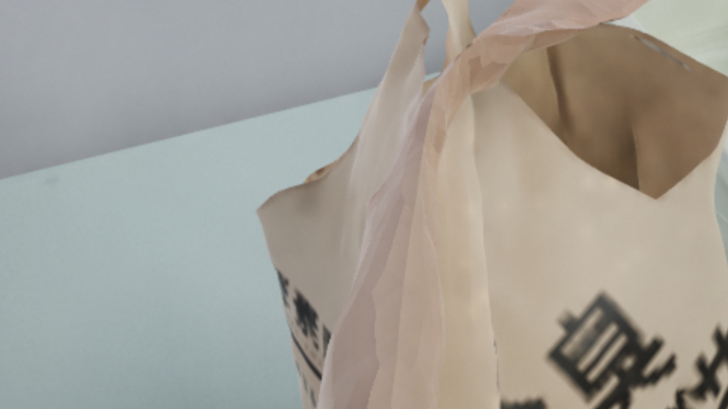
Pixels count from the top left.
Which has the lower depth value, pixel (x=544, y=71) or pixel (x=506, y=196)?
pixel (x=506, y=196)
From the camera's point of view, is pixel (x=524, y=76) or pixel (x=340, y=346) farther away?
pixel (x=524, y=76)
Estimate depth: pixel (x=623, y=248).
roughly 19 cm
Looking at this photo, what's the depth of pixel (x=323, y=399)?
roughly 9 cm
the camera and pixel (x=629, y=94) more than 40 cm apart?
no
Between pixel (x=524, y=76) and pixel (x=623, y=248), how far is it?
roughly 8 cm
